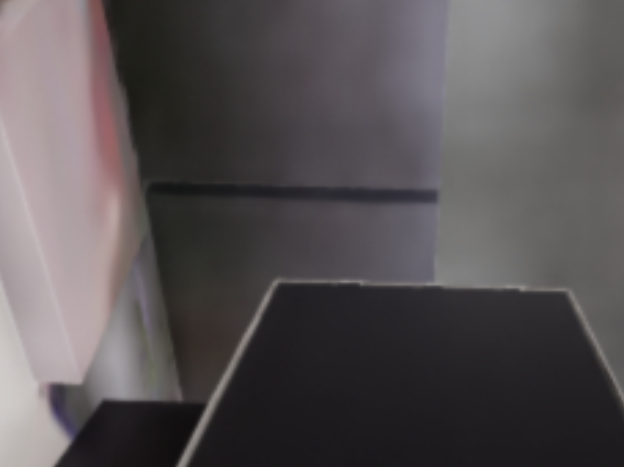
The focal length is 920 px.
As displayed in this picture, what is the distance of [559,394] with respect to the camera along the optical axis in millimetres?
133

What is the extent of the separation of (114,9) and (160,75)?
0.021 m

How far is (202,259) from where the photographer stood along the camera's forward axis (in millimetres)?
301

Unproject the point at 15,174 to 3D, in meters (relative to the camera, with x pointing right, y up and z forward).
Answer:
(-0.054, 0.010, 0.176)

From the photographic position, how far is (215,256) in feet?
0.984

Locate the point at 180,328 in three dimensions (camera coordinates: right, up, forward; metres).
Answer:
(-0.045, -0.033, 0.319)

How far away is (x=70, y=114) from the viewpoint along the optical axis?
20.1 centimetres

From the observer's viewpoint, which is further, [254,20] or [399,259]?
[399,259]

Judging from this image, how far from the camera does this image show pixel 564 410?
12.8 centimetres

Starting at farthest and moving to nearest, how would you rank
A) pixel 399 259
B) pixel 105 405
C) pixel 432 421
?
pixel 399 259 → pixel 105 405 → pixel 432 421

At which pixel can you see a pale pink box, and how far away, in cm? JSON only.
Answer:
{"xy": [45, 204], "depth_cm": 18.8}

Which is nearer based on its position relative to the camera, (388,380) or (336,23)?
(388,380)

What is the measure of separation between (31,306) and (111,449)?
0.165ft

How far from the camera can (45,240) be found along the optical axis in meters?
0.188

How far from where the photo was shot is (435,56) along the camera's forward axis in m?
0.254

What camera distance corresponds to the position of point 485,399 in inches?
5.18

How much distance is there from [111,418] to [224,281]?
2.95 inches

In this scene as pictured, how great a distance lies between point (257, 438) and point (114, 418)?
0.131 m
